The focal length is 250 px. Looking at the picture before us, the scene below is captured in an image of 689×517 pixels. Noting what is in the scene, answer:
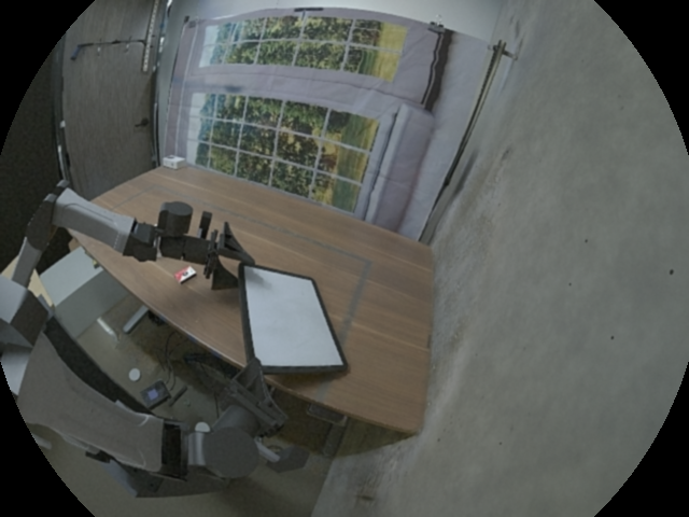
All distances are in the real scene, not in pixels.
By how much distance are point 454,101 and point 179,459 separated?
3.580 feet

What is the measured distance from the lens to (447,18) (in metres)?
0.879

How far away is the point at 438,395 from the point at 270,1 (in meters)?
2.268

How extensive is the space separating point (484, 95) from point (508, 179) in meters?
0.397

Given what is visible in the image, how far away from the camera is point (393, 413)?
0.430 m

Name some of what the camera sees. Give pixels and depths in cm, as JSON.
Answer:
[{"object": "whiteboard", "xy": [287, 327], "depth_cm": 48.1}]

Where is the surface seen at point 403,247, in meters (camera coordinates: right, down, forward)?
(0.224, -0.043, 0.927)

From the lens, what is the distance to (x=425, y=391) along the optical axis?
0.481 m

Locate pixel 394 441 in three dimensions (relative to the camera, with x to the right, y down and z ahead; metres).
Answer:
(0.124, 0.454, 0.491)

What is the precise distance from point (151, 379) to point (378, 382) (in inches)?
51.85

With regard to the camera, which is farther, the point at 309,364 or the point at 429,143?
the point at 429,143

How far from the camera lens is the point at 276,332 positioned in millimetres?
454

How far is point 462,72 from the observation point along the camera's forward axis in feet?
2.003

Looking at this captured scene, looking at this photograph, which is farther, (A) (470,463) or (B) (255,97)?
(B) (255,97)

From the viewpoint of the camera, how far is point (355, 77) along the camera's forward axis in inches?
28.85

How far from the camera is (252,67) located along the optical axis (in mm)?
799

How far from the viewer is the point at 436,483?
0.841 feet

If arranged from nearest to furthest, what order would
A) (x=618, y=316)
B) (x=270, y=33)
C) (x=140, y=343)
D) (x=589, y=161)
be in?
1. (x=618, y=316)
2. (x=589, y=161)
3. (x=270, y=33)
4. (x=140, y=343)
